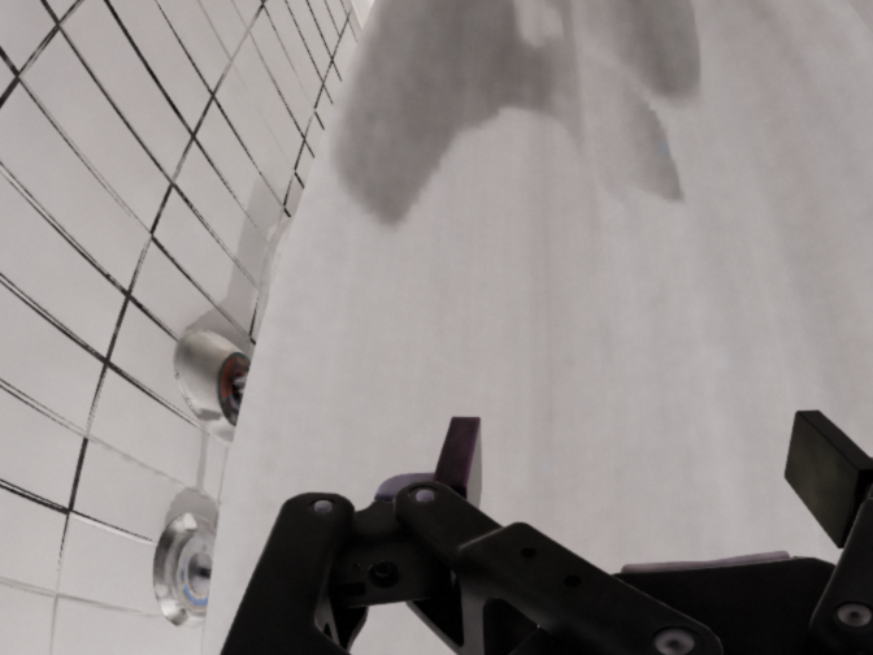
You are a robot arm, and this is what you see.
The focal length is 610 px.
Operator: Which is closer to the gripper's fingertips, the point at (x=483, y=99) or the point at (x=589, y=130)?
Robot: The point at (x=589, y=130).
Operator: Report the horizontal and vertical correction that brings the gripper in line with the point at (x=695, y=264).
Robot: Right: 2.1 inches, then up: 1.0 inches.
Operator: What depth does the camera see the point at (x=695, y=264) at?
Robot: 11.2 inches.
